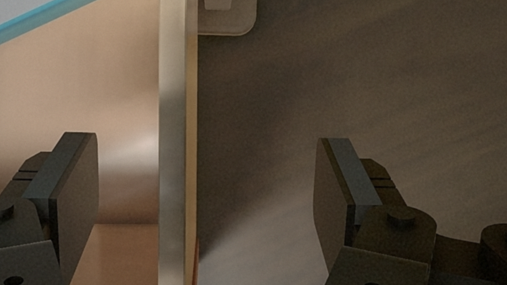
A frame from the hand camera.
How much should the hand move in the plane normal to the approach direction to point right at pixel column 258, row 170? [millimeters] 16 mm right / 30 mm down
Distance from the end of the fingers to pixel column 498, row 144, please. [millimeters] 128 mm
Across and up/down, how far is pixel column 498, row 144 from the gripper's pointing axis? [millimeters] 101 mm right / 22 mm down
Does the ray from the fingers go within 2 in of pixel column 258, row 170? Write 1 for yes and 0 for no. 1
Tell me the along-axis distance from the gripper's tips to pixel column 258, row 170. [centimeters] 7.1 cm
